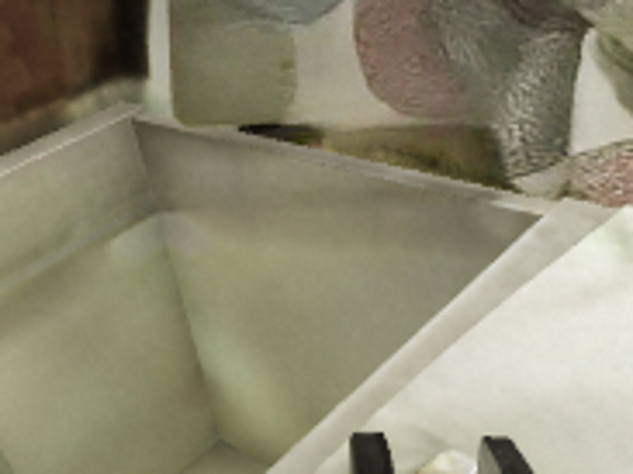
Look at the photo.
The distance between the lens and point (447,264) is 416 millimetres.
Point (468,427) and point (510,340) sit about 45 millimetres from each other.
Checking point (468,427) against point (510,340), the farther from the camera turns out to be point (510,340).
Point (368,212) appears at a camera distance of 440 millimetres.
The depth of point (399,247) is 435 millimetres.
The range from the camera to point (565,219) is 348 millimetres.
